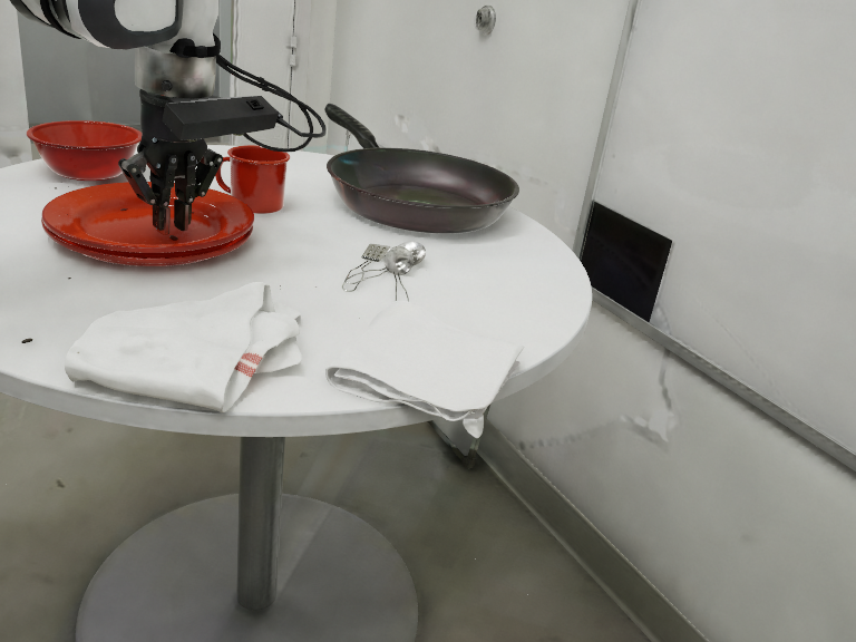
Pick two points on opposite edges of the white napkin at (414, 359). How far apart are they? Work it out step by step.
True size ≈ 15.2 cm
Opposite edges: (356, 340), (500, 389)
Size in pixels = √((500 - 356)² + (389 - 340)²) = 152 px
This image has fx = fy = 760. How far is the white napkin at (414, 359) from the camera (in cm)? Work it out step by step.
Distance from the camera = focal length · true size / size in pixels = 760 · 15.2 / 152 = 76.0 cm
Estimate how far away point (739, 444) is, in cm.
123.2
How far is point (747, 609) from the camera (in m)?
1.257
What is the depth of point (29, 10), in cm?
78.9
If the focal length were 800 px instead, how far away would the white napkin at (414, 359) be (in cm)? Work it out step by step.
Distance from the camera = focal length · true size / size in pixels = 800 · 15.2 / 152 = 80.0 cm
